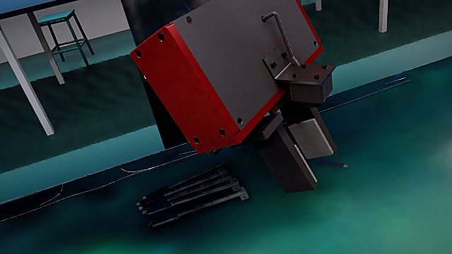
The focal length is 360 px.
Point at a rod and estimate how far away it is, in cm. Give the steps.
Pixel: (174, 217)
Edge pixels: (147, 225), (246, 192)
Apparent size = √((246 − 147)² + (225 − 192)²) = 104 px
True size ≈ 9.7 cm
Depth = focal length × true size ÷ apparent size = 360 × 9.7 ÷ 104 = 33.6 cm
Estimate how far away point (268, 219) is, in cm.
31.6
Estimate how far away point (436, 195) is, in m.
0.304
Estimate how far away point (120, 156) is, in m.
1.881
